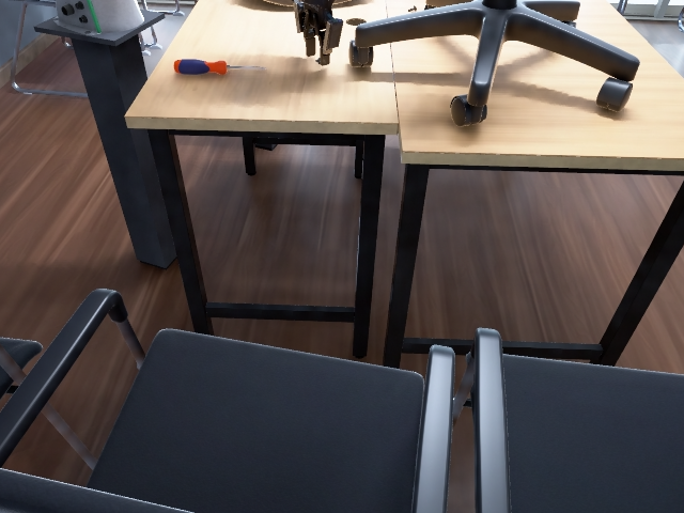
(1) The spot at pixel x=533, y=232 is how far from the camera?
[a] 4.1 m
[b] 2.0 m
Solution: b
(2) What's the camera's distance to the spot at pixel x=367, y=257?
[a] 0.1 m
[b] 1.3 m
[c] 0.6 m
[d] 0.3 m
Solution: b
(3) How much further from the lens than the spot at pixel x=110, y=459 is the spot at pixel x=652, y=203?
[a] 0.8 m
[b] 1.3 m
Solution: b
